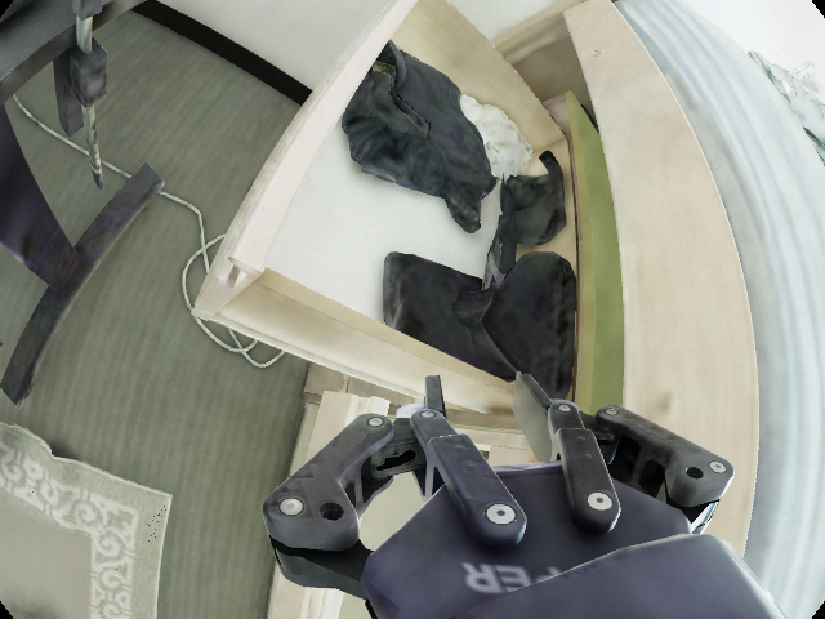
The camera is separated from the black clothing at x=423, y=143 by 46.5 cm.
The approach depth from the fingertips to the spot at pixel x=575, y=266 is about 38.1 cm.
From where the picture was taken, the spot at pixel x=407, y=185 is about 47.5 cm away.
To bring the tool in line with the spot at pixel x=687, y=263, nudge it right.
Depth-wise, along the approach, the spot at pixel x=687, y=263 lies in front of the fingers by 7.2 cm.
